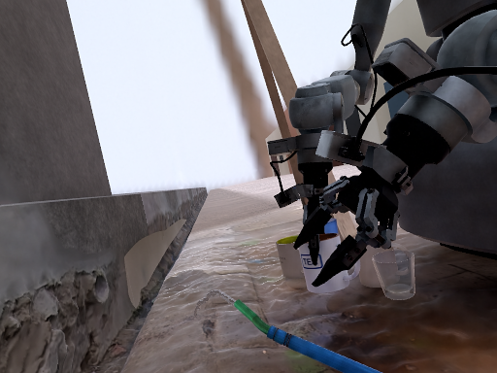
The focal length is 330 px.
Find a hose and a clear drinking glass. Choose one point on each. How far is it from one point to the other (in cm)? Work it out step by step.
Hose: at (293, 344), depth ≈ 45.3 cm
Clear drinking glass: at (387, 267), depth ≈ 61.3 cm
Difference across the image ≈ 20.8 cm
Depth difference = 61.3 - 45.3 = 16.0 cm
Distance = √(difference across the image² + depth difference²) = √(20.8² + 16.0²) = 26.2 cm
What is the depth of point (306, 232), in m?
0.419
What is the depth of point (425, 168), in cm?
64.8
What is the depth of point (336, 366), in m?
0.421
